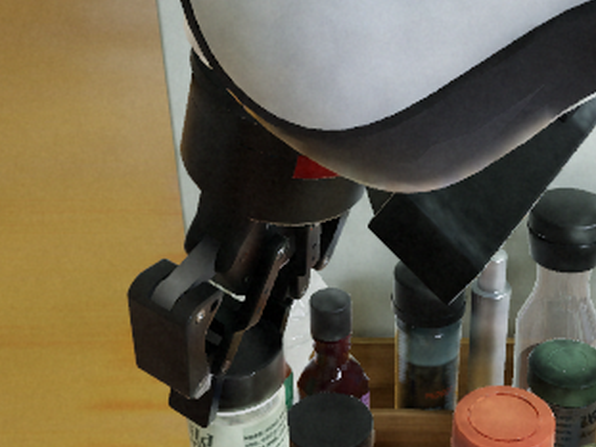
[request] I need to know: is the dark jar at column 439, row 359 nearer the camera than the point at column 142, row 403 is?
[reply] yes
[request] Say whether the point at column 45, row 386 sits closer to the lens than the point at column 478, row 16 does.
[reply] no
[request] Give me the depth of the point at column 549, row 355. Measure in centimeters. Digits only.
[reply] 63.7
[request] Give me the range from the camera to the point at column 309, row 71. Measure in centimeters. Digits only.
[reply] 19.9
